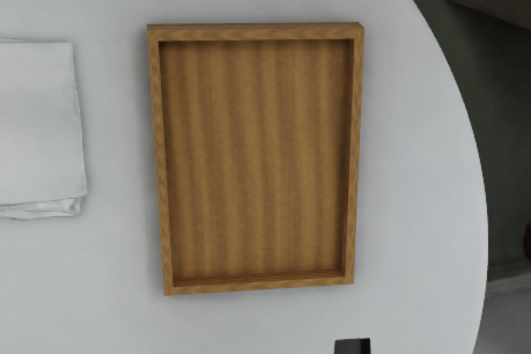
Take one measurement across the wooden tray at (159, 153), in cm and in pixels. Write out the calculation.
Physical size ≈ 23.2 cm
Endpoints: (151, 25), (169, 296)
Size in the image = √((169 − 151)² + (296 − 25)²) = 272 px
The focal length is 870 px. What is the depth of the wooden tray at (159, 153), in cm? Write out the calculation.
Depth = focal length × physical size ÷ size in the image = 870 × 23.2 ÷ 272 = 74.2 cm
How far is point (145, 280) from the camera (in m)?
0.782
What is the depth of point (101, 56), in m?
0.688
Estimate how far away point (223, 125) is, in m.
0.723
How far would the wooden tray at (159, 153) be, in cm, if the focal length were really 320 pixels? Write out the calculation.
Depth = focal length × physical size ÷ size in the image = 320 × 23.2 ÷ 272 = 27.3 cm
